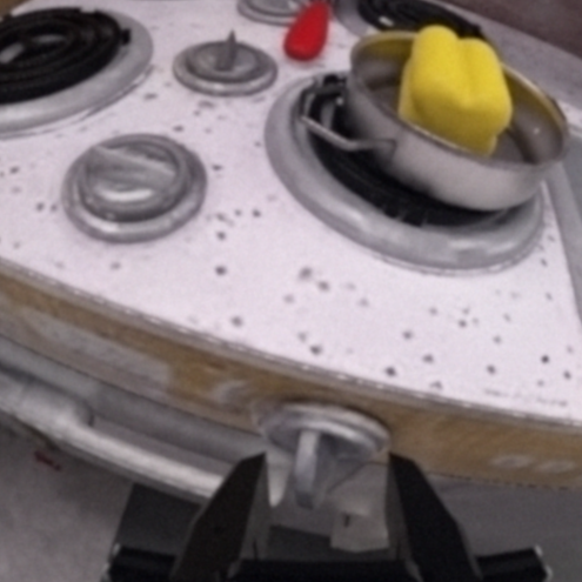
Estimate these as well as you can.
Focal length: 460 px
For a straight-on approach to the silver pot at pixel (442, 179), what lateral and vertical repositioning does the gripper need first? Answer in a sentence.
Translate 4 cm right and 9 cm up.

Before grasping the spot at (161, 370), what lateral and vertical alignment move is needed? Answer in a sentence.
The move is 6 cm left and 2 cm up.

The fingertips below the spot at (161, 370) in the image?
Yes.

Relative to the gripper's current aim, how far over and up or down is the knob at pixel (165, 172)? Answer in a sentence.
Move 6 cm left and 9 cm up to align with the knob at pixel (165, 172).

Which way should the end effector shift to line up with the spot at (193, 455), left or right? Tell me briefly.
Left, that's it.

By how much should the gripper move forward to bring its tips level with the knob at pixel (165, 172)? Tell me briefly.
Around 4 cm forward.

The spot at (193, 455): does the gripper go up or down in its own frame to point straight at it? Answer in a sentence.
For pointing at the spot at (193, 455), the required vertical shift in the tool frame is down.

